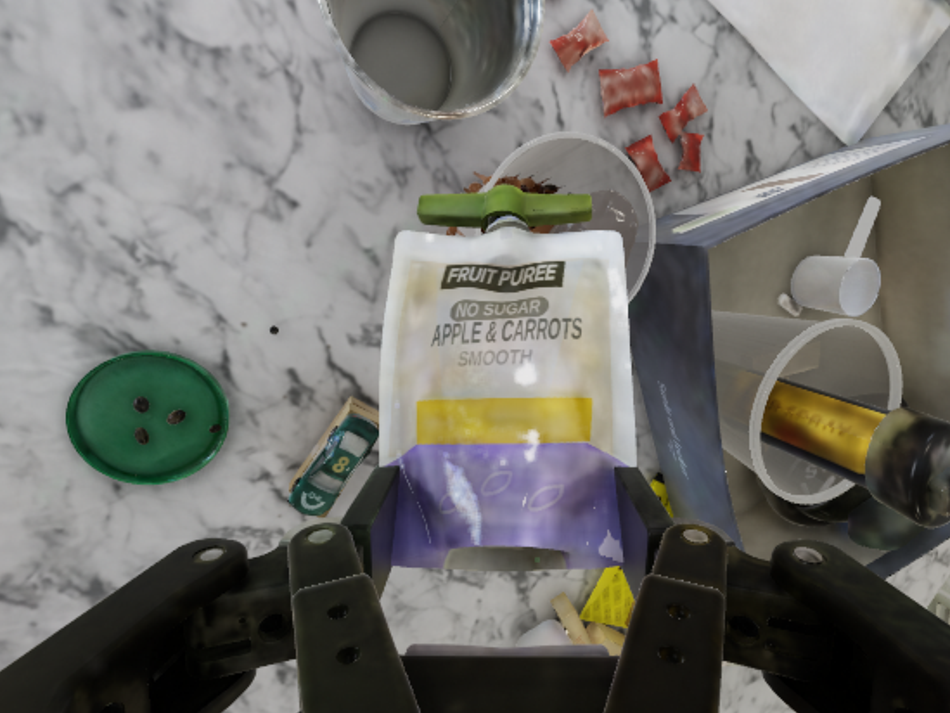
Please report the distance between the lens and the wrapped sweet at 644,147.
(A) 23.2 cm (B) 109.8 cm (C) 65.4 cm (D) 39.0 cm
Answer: D
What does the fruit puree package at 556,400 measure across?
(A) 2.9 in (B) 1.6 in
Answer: A
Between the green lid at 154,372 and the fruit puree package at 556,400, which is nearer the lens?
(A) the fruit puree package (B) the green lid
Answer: A
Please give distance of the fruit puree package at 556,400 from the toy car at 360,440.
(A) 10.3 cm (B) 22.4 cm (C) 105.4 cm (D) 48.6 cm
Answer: B
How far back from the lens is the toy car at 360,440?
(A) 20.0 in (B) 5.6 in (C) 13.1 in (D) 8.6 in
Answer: C
